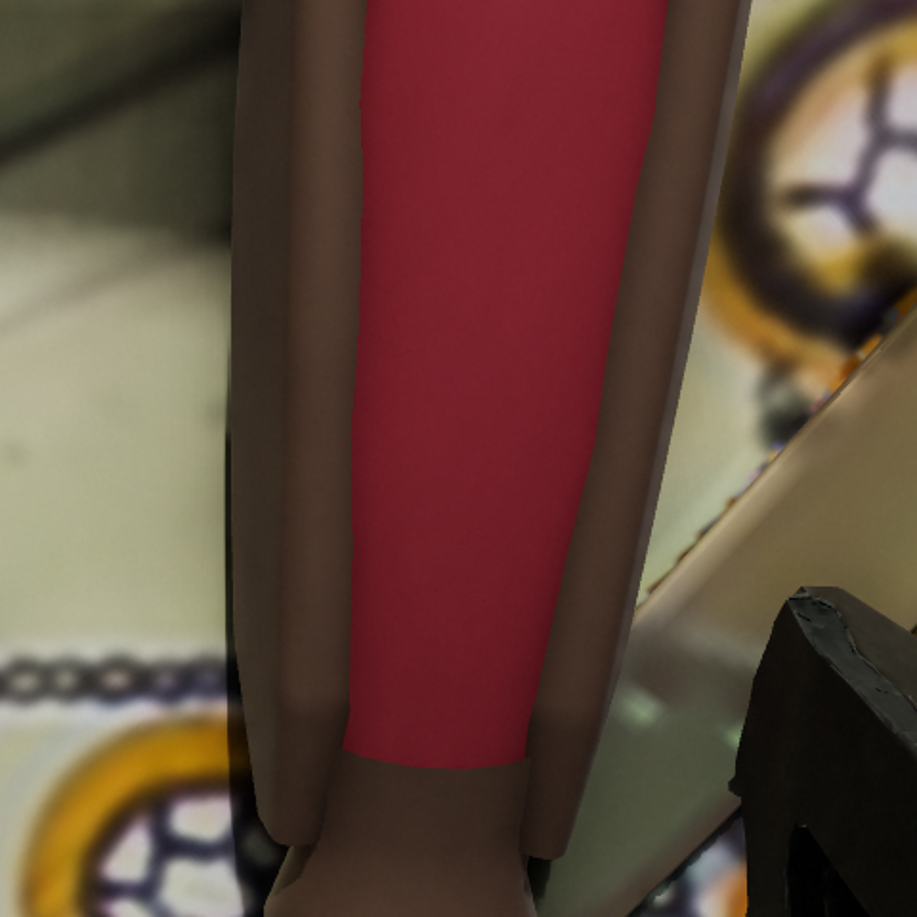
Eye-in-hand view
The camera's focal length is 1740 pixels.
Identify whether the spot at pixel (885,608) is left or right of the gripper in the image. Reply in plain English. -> From the hand's current position, the spot at pixel (885,608) is to the right.
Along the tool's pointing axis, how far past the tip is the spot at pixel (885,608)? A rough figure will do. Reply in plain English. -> Measured along the approach axis, the fingertips are short of the spot at pixel (885,608) by 1 inch.
